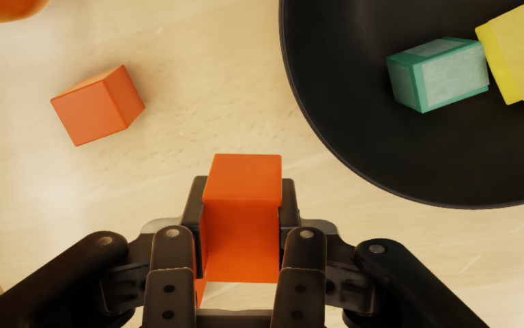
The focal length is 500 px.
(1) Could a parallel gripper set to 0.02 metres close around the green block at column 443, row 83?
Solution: no
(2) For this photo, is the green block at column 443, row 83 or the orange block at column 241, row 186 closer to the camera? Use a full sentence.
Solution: Between the orange block at column 241, row 186 and the green block at column 443, row 83, the nearer to the camera turns out to be the orange block.
